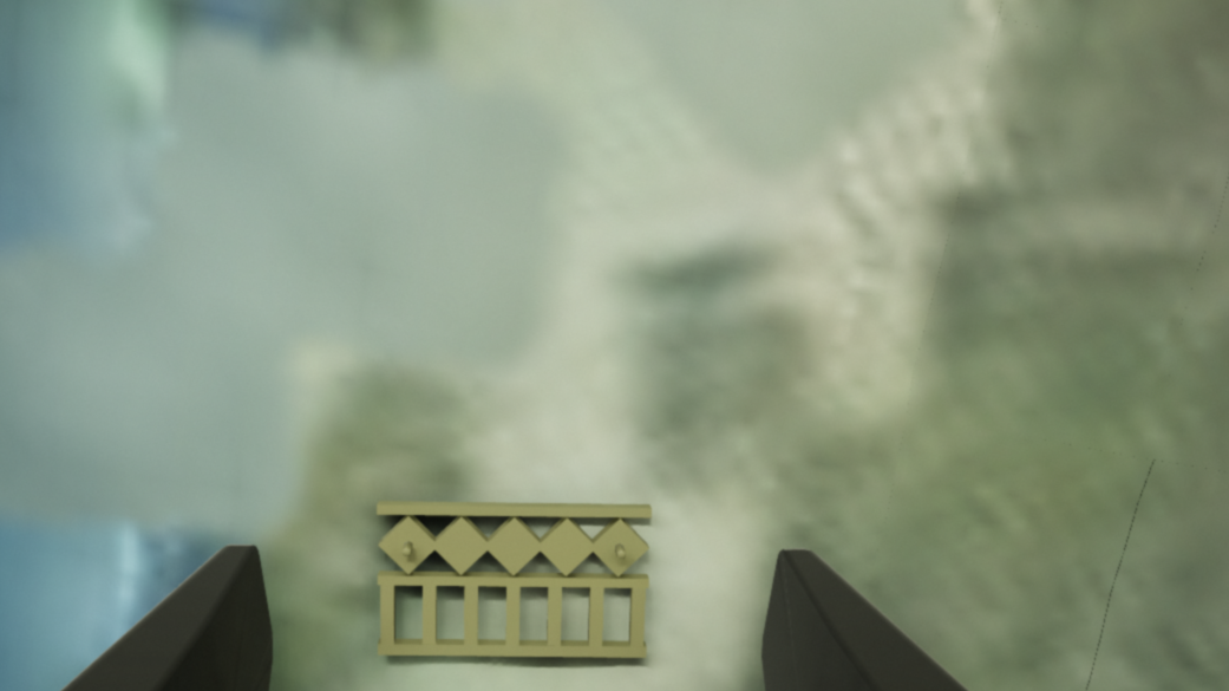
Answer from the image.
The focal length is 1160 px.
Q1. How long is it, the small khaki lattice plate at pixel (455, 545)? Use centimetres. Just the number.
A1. 3

